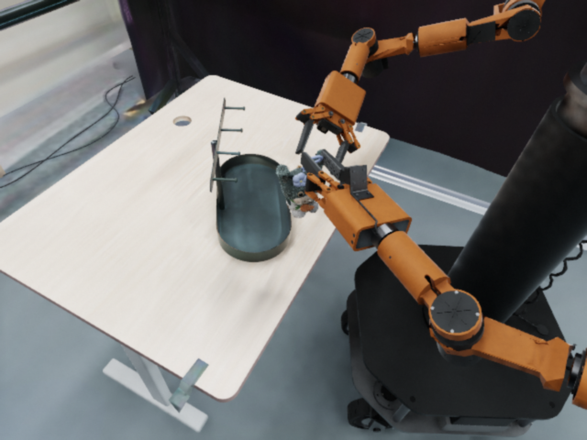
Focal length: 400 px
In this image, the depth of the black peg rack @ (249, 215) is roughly 0.861 meters.
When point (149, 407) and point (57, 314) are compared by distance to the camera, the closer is point (149, 407).
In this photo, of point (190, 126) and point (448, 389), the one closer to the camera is point (448, 389).
